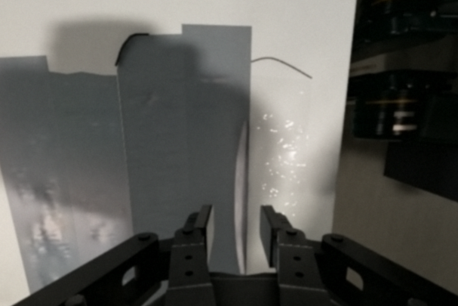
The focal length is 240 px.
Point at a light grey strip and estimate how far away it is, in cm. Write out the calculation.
Location: (241, 168)
Edge pixels: (239, 268), (242, 127)
Size in pixels = sqrt((242 - 239)**2 + (268 - 127)**2) = 141 px
Actual size ~ 12.2 cm
Distance from the camera = focal length * actual size / size in pixels = 240 * 12.2 / 141 = 20.8 cm
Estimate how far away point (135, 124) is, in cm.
18.8
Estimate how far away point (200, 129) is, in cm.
18.8
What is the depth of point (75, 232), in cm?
21.0
